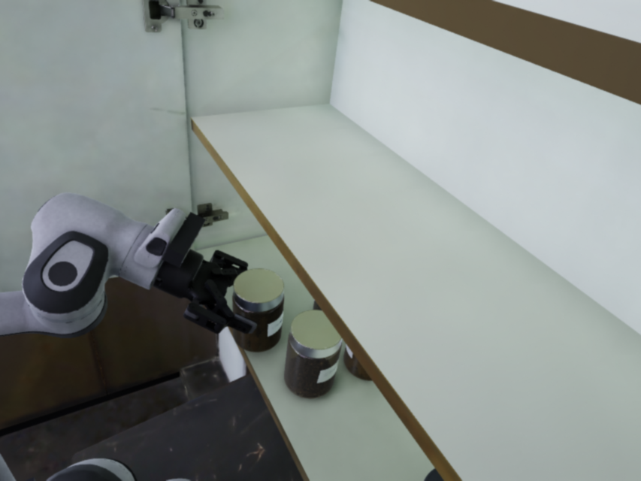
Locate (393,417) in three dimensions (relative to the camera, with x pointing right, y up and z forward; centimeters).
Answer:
(11.1, -26.8, 68.8)

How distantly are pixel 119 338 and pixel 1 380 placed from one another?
0.45m

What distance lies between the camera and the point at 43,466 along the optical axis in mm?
1992

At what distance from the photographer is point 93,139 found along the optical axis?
2.431 ft

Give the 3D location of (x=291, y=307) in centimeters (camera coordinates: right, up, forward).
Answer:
(-5.3, -12.6, 85.2)

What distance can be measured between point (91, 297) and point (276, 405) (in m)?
0.30

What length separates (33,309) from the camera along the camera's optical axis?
60.1 centimetres

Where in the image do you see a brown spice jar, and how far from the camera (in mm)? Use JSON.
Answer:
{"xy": [267, 328], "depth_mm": 709}

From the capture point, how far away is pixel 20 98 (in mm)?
669

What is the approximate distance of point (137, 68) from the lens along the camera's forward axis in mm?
704

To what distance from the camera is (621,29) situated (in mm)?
188

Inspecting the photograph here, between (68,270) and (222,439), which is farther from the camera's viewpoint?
(222,439)

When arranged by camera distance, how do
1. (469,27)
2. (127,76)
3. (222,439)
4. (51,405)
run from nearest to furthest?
(469,27), (127,76), (222,439), (51,405)

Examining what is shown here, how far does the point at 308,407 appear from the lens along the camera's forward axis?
68.6 cm

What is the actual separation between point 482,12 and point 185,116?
2.107 feet

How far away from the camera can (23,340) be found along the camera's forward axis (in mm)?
1822

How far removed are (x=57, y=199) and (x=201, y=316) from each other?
255 millimetres
